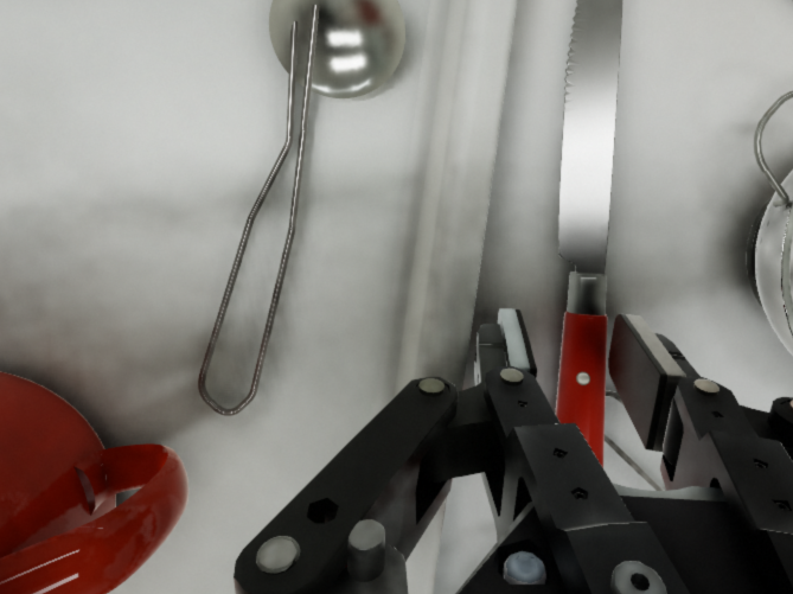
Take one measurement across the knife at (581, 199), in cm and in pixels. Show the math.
Physical size ≈ 1.7 cm
Edge pixels: (558, 199), (610, 201)
Size in the image = √((610 - 558)² + (201 - 199)²) = 52 px
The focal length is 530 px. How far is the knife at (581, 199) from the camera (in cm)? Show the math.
Distance = focal length · physical size / size in the image = 530 · 1.7 / 52 = 17.3 cm
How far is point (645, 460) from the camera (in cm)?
19.2
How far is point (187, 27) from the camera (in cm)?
15.5
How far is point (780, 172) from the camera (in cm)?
19.6
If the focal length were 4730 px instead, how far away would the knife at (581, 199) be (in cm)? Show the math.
Distance = focal length · physical size / size in the image = 4730 · 1.7 / 52 = 154.6 cm
